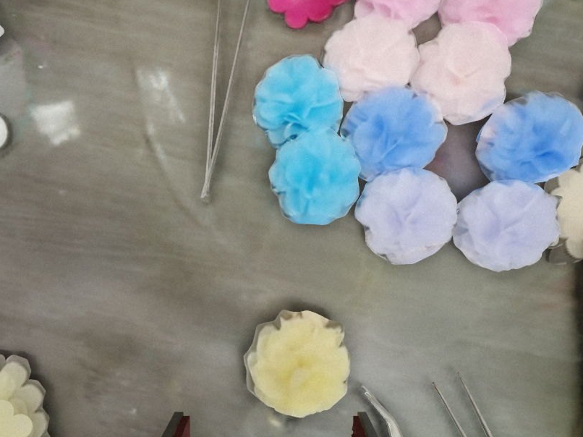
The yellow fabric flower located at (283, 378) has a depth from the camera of 6 in.
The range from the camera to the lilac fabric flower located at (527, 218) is 6 in.
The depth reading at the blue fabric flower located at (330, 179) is 6 in.
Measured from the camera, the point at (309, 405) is 6 in away.
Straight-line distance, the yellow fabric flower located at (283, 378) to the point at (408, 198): 4 in.
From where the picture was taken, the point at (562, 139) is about 6 in away.
